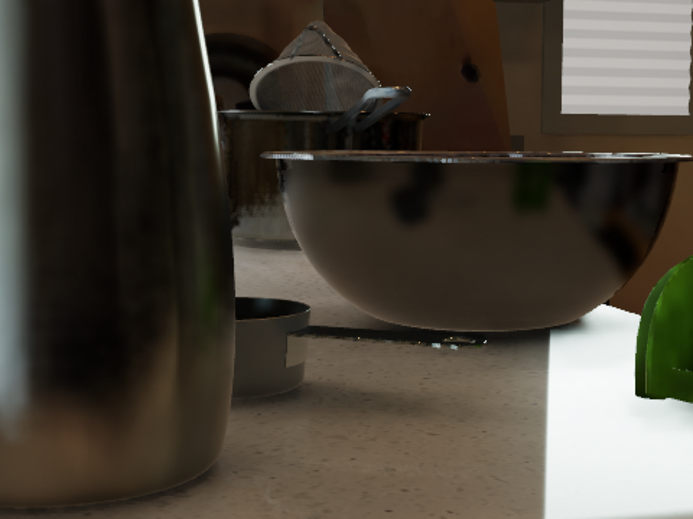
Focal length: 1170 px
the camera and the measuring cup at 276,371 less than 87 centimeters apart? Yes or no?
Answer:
Yes.
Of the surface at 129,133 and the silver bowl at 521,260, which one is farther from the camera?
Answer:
The silver bowl at 521,260 is deeper.
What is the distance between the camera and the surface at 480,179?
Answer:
Around 45.3 centimeters.
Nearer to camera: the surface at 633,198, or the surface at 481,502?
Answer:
The surface at 481,502, I think.
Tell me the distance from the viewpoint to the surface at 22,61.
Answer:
Somewhere near 25.5 centimeters.
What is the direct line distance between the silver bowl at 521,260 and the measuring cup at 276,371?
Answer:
Roughly 13.1 centimeters in a straight line.
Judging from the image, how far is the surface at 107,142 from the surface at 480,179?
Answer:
Somewhere around 22.0 centimeters.
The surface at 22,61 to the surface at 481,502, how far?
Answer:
14.3 centimeters
